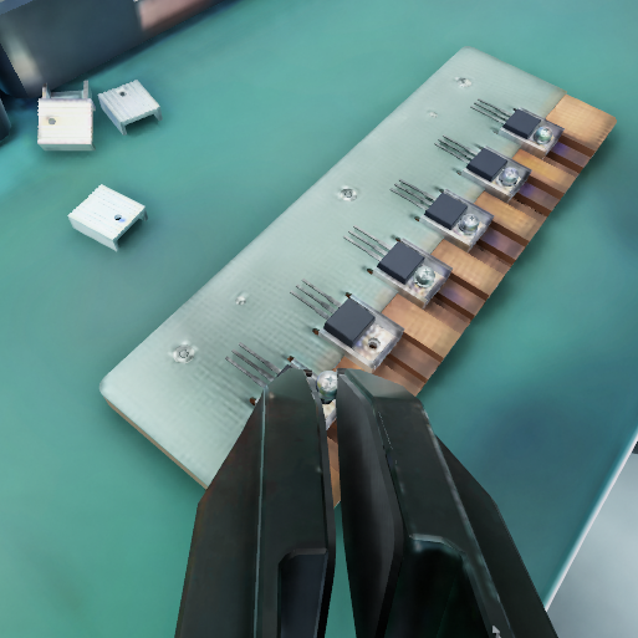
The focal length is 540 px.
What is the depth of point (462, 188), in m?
0.17
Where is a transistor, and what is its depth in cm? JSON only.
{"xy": [352, 331], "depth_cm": 13.6}
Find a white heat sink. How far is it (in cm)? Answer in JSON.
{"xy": [100, 219], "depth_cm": 15.7}
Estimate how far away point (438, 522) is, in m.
0.06
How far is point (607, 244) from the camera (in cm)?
16.8
